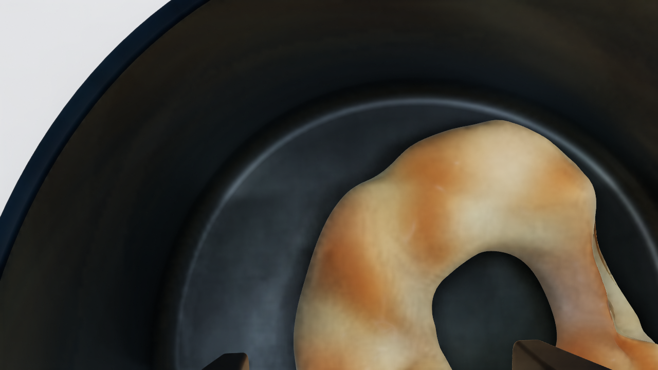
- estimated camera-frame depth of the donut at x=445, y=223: 155 mm.
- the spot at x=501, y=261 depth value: 177 mm.
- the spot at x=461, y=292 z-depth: 176 mm.
